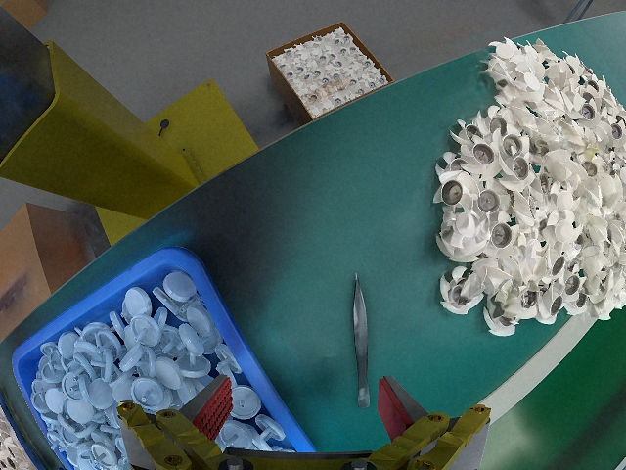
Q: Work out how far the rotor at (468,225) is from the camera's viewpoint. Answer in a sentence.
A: That's 0.234 m.
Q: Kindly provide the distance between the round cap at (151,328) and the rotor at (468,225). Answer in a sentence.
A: My estimate is 0.287 m.
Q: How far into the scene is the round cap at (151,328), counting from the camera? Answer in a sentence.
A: It's about 0.233 m away.
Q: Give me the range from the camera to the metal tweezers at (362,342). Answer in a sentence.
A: I'd estimate 0.263 m.
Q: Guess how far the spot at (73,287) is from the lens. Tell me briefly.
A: 0.270 m, roughly.
